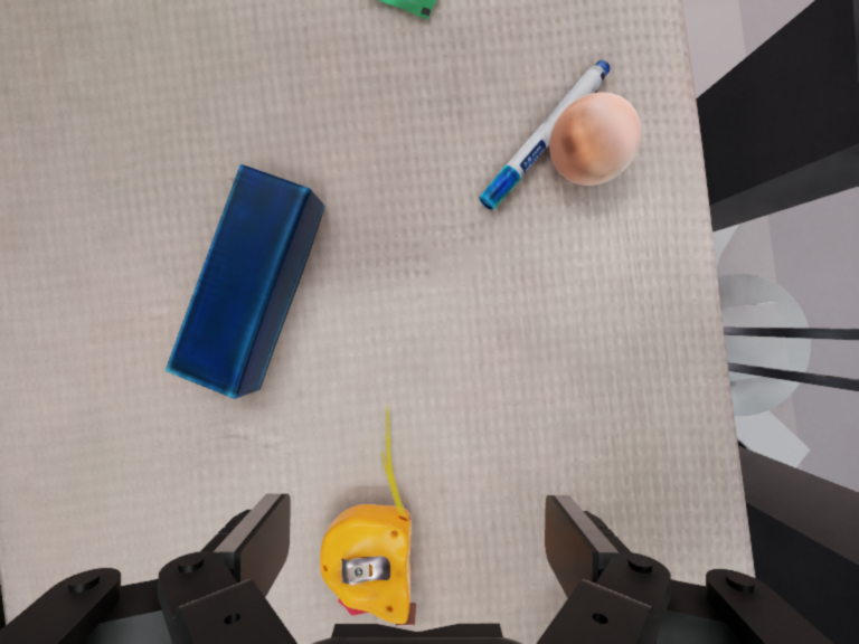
is the yellow tape measure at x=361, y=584 more right than the gripper fingers
A) No B) Yes
A) No
is the blue box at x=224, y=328 more right than the gripper fingers
A) Yes B) No
B) No
is the orange pink ball more right than the gripper fingers
A) No B) Yes
B) Yes
